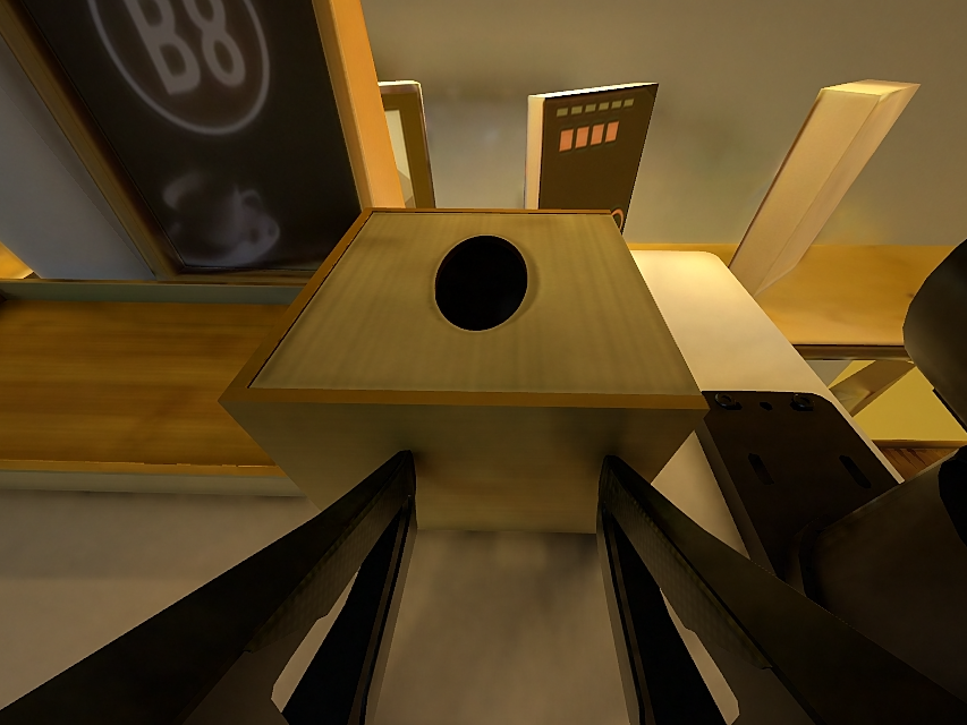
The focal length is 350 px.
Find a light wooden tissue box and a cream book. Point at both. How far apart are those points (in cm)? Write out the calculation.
Light wooden tissue box: at (567, 323), depth: about 10.5 cm
Cream book: at (802, 198), depth: about 37.3 cm
Gap in the image plane: about 33.9 cm
Depth gap = 37.3 - 10.5 = 26.8 cm
Distance = sqrt(gap in the image plane^2 + depth gap^2) = sqrt(33.9^2 + 26.8^2) = 43.2 cm
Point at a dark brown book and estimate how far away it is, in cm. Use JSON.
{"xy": [584, 154], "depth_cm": 36.0}
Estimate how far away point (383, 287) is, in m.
0.119
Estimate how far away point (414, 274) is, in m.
0.125
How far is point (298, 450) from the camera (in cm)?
9.9
